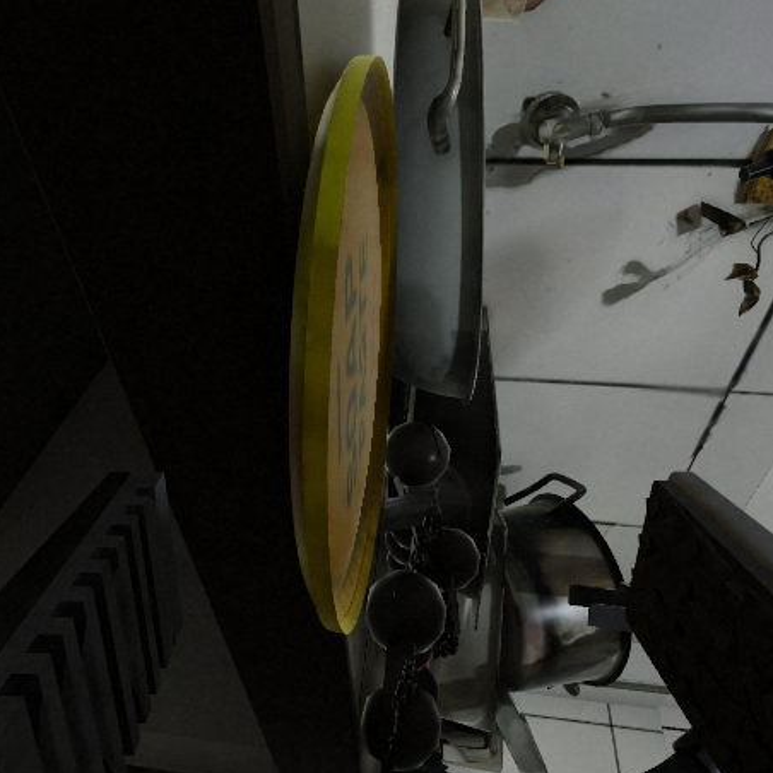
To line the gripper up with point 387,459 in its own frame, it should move 13 millimetres to the right and 92 millimetres down.
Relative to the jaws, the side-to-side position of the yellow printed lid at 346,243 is 7 millimetres to the left.
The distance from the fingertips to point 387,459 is 229 millimetres.
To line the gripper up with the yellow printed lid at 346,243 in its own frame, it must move 35 millimetres up.
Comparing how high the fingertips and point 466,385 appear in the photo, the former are lower.
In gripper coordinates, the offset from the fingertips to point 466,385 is 79 millimetres to the right, 97 millimetres down and 338 millimetres forward.
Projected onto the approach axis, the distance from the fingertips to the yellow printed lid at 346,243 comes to 47 millimetres.
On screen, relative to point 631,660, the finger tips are higher.
